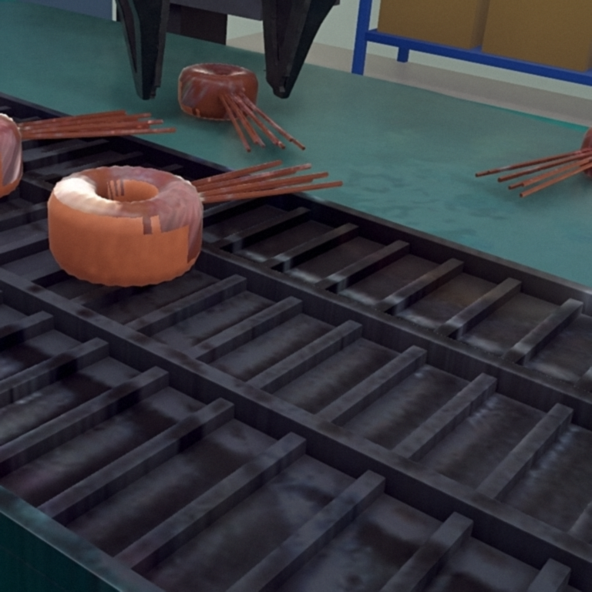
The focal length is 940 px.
I'd like the distance from the camera to the copper coil at (x=201, y=98). In inches, please. Reply in plain English. Answer: It's roughly 15 in from the lens.
How far does pixel (x=111, y=449) lie from the point of view of this shot? In inches, please. Reply in plain English. Answer: Looks like 6 in.
What's the z-distance of pixel (x=233, y=467) from the camera? In inches, please. Reply in plain English. Answer: Somewhere near 6 in.
What distance is pixel (x=206, y=378) from the camera at? In inches, please. Reply in plain English. Answer: Maybe 7 in.
How far is pixel (x=130, y=412) from where the picture was taken? In inches, please. Reply in plain English. Answer: It's 7 in away.
Along the viewing direction, how far away is pixel (x=312, y=489)? In inches, please. Reply in plain English. Answer: About 6 in from the camera.
